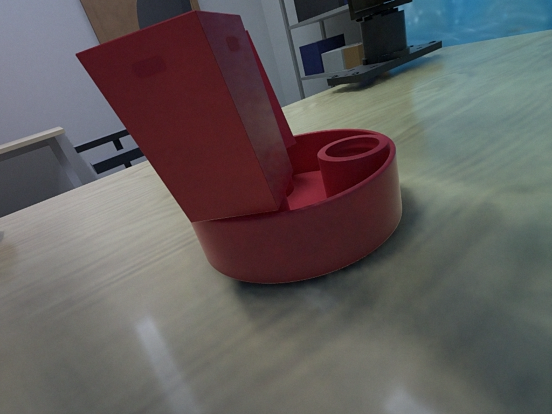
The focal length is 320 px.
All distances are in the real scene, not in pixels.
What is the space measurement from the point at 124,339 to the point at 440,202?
142 mm

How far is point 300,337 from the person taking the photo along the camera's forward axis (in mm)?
99

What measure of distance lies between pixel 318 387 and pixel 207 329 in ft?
0.15

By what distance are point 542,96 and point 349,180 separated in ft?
0.63

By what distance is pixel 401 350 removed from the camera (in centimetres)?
8.6

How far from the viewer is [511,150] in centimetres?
16.8

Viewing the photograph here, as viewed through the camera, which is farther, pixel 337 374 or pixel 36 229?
pixel 36 229

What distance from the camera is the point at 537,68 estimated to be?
293mm

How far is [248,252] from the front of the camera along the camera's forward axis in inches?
4.70

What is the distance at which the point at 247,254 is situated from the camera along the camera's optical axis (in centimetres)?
12.0

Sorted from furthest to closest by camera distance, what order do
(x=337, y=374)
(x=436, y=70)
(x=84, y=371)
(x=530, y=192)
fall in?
(x=436, y=70) → (x=530, y=192) → (x=84, y=371) → (x=337, y=374)

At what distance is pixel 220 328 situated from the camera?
0.364ft

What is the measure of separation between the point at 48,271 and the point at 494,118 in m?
0.30

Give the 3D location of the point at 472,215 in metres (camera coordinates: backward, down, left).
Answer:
(-0.129, 0.004, -0.079)

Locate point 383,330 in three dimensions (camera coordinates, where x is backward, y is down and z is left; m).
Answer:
(-0.093, 0.036, -0.031)

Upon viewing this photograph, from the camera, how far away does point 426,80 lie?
14.77 inches

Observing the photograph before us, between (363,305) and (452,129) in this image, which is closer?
(363,305)
